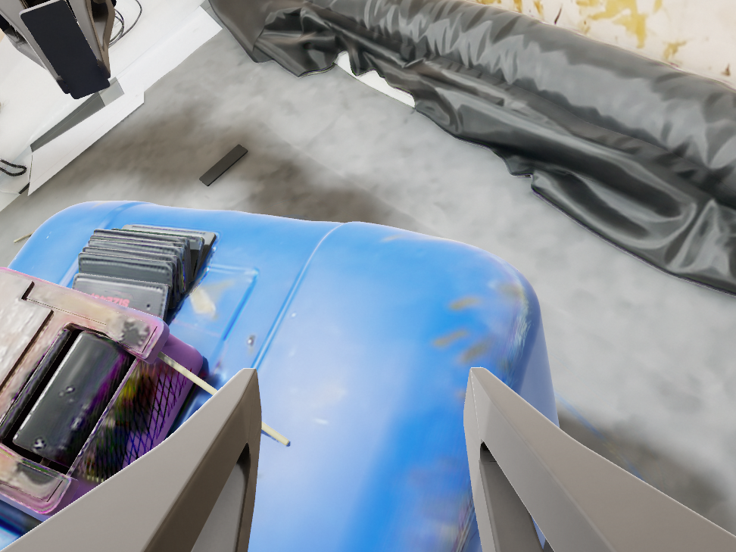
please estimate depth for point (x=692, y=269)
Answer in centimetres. I'd estimate 44.8 centimetres.
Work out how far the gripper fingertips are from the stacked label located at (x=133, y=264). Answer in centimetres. Close to 21.2 centimetres.
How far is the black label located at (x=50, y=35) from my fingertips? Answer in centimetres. The gap is 29.0 centimetres.
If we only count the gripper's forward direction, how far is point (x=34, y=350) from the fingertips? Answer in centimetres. Estimated 9.9 centimetres.
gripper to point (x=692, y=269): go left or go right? Should be right.
